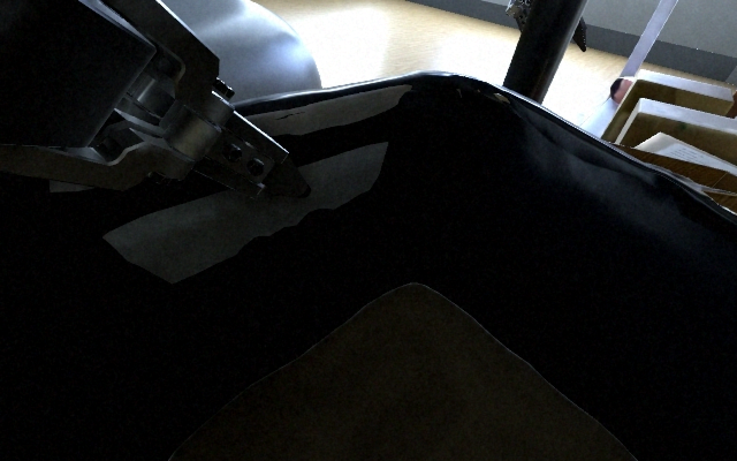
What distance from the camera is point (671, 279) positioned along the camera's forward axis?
0.515 ft

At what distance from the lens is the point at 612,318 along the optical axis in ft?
0.59

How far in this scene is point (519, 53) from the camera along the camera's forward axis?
24.2 cm

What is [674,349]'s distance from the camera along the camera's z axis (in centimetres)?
16.5

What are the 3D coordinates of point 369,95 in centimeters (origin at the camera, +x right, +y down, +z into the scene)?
(0.0, -5.9, 15.5)

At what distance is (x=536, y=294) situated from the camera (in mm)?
206

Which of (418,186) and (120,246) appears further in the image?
(418,186)

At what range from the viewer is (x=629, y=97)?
618mm

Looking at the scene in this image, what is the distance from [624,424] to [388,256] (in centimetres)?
16.3

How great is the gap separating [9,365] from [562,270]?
8.73 inches

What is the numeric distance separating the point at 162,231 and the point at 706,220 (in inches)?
8.27

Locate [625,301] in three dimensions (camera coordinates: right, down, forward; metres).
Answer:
(0.126, 0.035, 0.173)

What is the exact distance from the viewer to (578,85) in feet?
4.63

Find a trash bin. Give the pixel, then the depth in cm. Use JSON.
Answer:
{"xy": [180, 229], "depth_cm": 12.6}

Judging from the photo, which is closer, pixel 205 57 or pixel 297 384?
pixel 205 57

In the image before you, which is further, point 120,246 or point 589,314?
point 589,314

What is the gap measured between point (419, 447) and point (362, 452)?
0.084 ft

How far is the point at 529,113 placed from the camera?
0.18m
